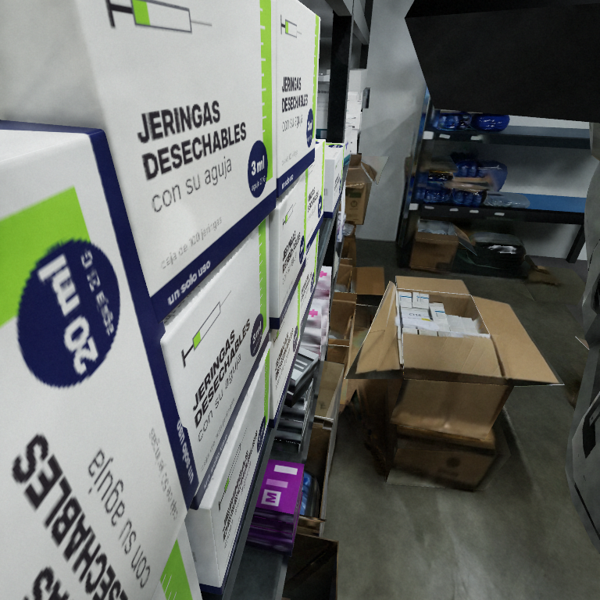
### Need the farther of the spot at pixel (223, 244) and the spot at pixel (369, 593) from the camera. Return JSON.
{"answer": "spot at pixel (369, 593)"}

### the open brown carton at (426, 380) or the spot at pixel (91, 80) nearer to camera
Return JSON.
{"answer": "spot at pixel (91, 80)"}

### Give me the range from the camera to the spot at pixel (78, 117). Use centimeters. Return JSON.
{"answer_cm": 13.7}

### In this picture, how far from the camera is the spot at pixel (291, 584) in centimeters? Return JSON.
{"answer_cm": 127.6}

### what is distance of the spot at pixel (16, 392) to the camera
Use centimeters. Return JSON.
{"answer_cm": 10.6}

